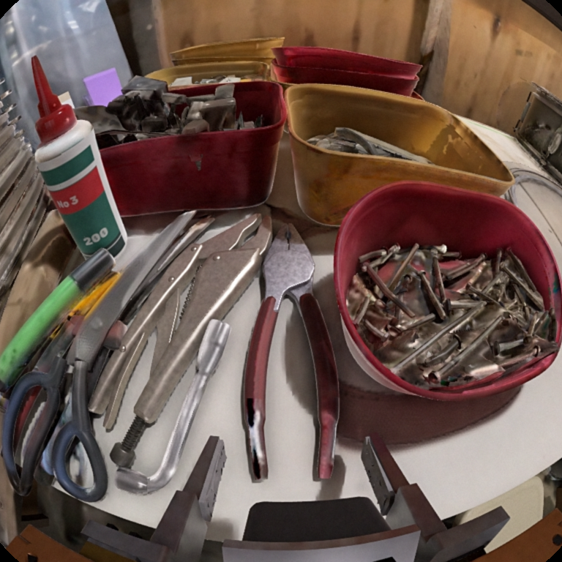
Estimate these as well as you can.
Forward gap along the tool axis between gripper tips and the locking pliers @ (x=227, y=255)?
3.6 inches or so.
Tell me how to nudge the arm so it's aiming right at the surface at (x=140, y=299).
Just 4.4 inches left and 2.3 inches up.
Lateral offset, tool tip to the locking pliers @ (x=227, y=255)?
That's 1.8 inches left.
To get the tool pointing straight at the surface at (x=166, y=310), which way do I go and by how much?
3.3 inches left and 2.1 inches up to line up with the surface at (x=166, y=310).
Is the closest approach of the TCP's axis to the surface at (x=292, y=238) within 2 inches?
No
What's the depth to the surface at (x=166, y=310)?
The depth is 6.6 inches.
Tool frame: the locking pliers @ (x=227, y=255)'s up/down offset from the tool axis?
3.5 inches up.
